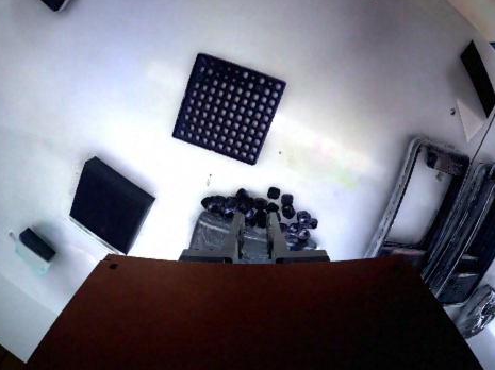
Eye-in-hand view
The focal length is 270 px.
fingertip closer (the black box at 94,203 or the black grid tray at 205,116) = the black grid tray
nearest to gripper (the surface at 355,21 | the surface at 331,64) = the surface at 331,64
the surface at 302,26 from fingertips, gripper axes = right 40 millimeters, up 155 millimeters and forward 51 millimeters
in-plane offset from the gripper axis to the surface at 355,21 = right 88 millimeters and up 163 millimeters
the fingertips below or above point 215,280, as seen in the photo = above
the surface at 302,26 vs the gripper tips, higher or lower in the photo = higher
